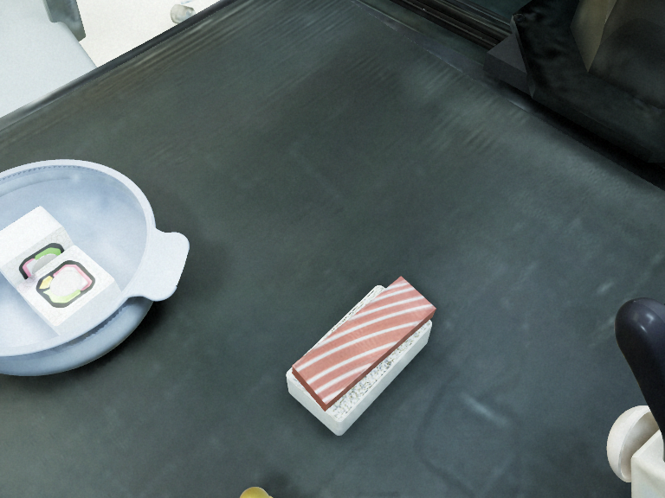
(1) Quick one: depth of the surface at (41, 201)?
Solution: Approximately 14 inches.
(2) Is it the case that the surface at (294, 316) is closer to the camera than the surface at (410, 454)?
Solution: No.
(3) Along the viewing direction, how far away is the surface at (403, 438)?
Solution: Approximately 12 inches.
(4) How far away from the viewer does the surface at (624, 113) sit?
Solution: Approximately 15 inches.
